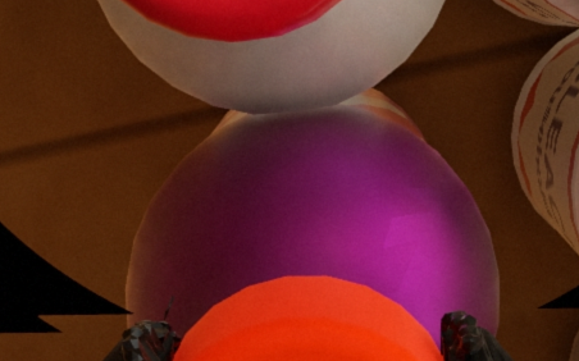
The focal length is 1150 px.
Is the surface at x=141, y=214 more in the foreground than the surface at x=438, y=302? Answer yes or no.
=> No.
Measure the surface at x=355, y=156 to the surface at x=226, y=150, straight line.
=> 1.8 cm.
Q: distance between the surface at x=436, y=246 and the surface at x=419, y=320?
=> 1.5 cm.
